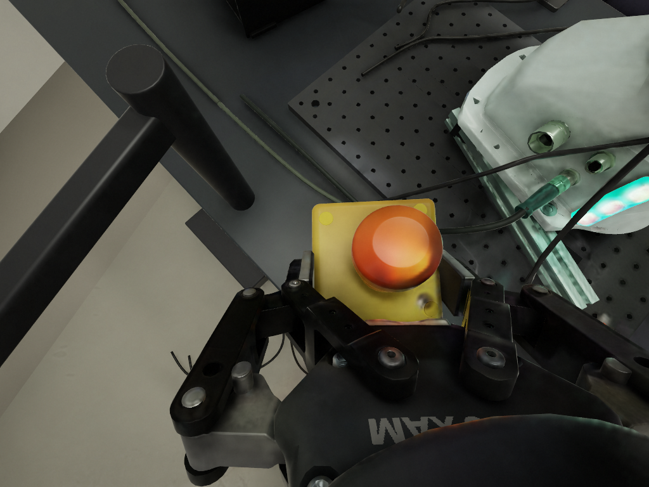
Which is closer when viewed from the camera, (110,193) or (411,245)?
(411,245)

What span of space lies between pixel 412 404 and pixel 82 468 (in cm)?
141.2

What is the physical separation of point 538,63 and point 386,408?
0.30m

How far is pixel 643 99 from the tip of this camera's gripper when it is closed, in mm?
218

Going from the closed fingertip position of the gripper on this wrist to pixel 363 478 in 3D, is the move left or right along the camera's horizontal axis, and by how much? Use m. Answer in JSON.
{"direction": "left", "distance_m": 0.023}

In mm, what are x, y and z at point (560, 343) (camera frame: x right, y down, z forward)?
(85, 36, 97)

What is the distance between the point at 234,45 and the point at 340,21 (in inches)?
6.01

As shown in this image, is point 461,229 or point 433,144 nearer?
point 461,229

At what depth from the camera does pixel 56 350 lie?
100.5cm

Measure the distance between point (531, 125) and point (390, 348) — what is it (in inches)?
11.06

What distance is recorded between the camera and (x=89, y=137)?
119.1 cm

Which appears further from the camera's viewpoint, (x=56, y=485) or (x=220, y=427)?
(x=56, y=485)

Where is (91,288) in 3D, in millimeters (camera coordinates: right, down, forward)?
(-908, 174, 1053)

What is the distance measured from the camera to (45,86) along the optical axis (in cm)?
124.8

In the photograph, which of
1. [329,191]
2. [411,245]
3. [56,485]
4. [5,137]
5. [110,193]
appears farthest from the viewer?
[5,137]

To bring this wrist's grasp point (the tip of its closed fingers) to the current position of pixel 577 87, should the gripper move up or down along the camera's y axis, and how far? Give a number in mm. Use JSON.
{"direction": "up", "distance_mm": 131}

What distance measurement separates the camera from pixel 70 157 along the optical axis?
1.17 m

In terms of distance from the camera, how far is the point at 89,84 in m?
0.36

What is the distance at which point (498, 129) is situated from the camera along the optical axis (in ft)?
0.91

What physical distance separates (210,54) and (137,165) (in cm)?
29.8

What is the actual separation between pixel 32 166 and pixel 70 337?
0.76m

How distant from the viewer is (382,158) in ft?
1.07

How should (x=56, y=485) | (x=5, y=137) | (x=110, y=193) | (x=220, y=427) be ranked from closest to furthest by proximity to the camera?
(x=220, y=427)
(x=110, y=193)
(x=56, y=485)
(x=5, y=137)

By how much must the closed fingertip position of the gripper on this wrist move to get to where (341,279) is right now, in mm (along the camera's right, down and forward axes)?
(-19, 9, -24)

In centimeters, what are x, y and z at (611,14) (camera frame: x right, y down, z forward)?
(40.2, -32.0, 37.8)

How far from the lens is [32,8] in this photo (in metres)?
0.39

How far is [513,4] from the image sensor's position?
1.257ft
